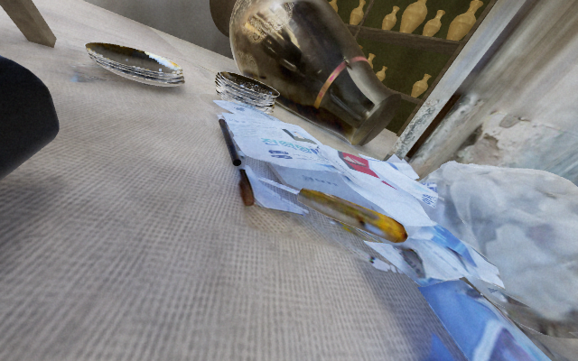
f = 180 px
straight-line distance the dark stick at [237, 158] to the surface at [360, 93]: 25 inches
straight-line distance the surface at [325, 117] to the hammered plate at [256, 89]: 13 inches
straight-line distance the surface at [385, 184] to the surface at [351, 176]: 3 inches
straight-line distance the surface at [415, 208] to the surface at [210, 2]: 75 inches
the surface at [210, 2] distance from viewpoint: 52 inches
